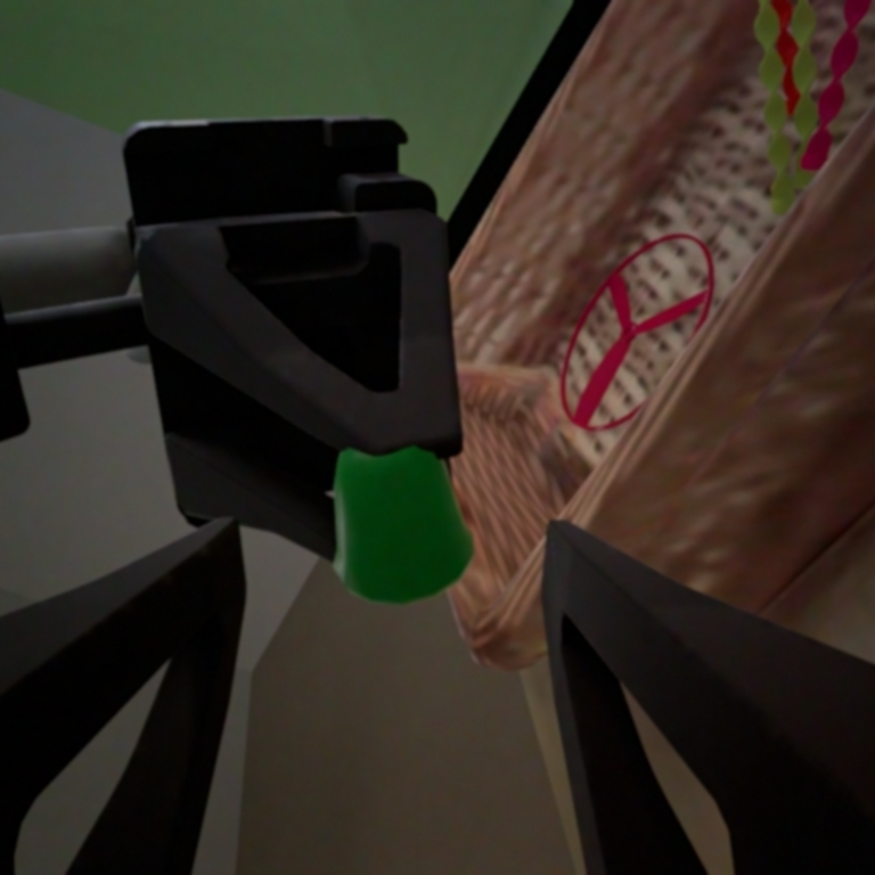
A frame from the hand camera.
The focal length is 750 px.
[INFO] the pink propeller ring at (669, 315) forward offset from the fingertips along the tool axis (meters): 0.308
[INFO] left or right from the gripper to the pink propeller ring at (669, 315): right
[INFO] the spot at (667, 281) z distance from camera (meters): 0.437
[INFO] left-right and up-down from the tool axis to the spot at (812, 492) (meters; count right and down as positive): (0.142, 0.069)
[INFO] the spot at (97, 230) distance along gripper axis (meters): 0.242
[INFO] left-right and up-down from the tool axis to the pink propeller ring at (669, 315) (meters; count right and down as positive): (0.145, 0.061)
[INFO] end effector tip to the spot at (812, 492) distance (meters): 0.206
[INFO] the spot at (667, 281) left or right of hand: right
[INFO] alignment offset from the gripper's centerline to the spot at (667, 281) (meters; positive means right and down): (0.152, 0.051)
